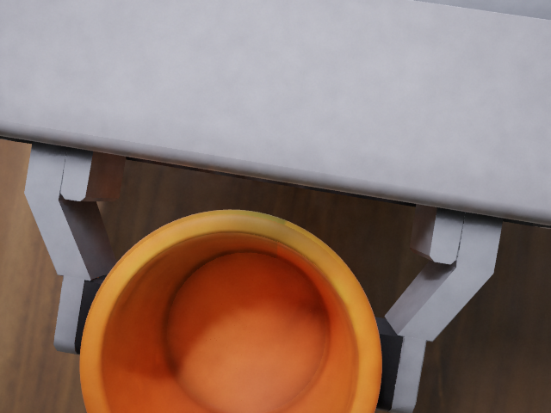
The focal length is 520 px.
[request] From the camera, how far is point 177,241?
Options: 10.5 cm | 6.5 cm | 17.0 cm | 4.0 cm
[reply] 10.5 cm
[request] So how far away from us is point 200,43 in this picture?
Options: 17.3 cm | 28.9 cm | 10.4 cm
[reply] 10.4 cm
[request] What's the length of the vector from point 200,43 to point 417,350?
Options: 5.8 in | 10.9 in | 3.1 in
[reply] 3.1 in
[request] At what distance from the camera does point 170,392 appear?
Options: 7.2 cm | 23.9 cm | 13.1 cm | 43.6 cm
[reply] 13.1 cm
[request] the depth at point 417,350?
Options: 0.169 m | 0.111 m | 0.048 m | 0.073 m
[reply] 0.111 m
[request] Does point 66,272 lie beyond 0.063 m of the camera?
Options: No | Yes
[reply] Yes
